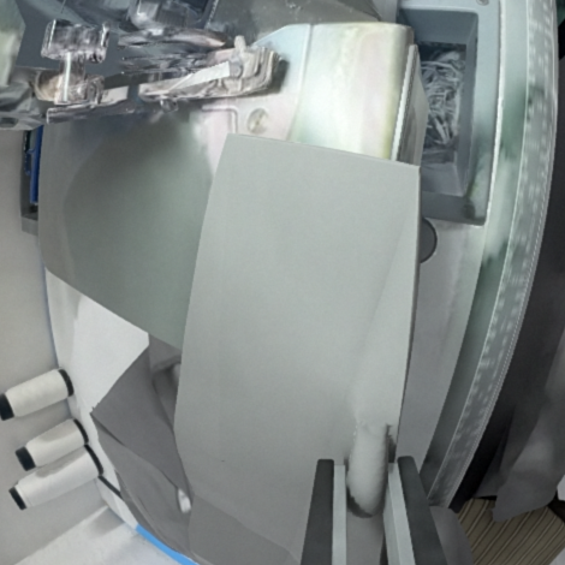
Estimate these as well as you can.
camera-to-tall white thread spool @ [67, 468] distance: 0.433 m.
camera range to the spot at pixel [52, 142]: 0.164 m.
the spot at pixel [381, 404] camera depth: 0.078 m.
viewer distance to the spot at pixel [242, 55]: 0.083 m.
